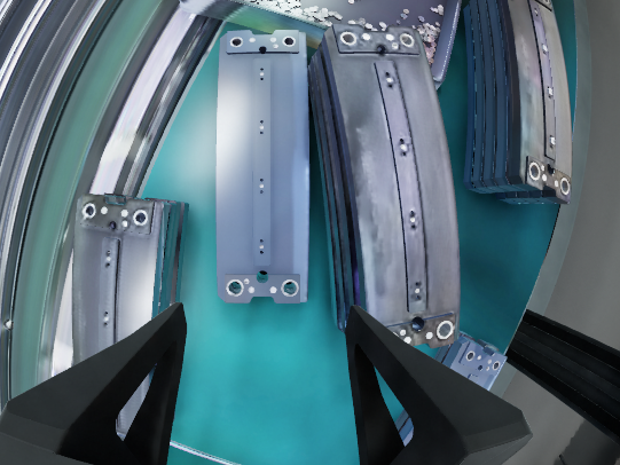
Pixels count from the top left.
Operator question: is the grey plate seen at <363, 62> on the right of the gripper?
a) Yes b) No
a
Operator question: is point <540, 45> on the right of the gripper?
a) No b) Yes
b
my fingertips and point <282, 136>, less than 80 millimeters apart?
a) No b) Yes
a
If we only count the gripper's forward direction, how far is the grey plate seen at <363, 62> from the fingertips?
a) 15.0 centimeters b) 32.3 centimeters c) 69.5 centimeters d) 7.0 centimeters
d
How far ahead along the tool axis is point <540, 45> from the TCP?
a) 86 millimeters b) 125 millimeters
a
